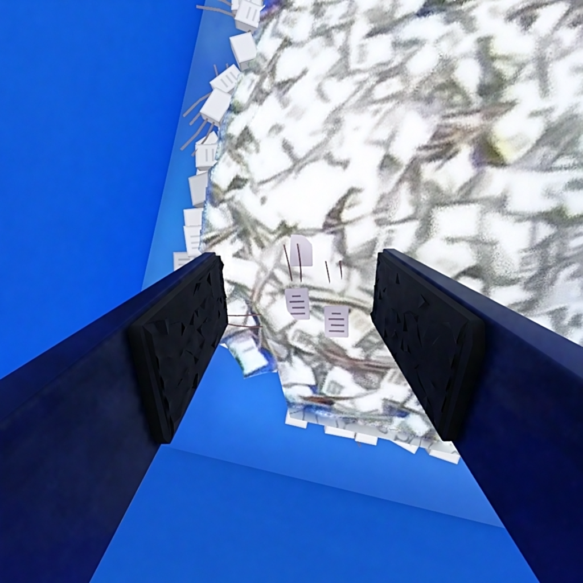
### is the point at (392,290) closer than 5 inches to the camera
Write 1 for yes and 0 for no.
1

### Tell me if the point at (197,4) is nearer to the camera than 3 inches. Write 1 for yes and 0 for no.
0

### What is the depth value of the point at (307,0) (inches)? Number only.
5.1

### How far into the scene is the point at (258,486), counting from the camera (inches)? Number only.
5.1

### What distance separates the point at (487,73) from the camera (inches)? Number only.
4.6

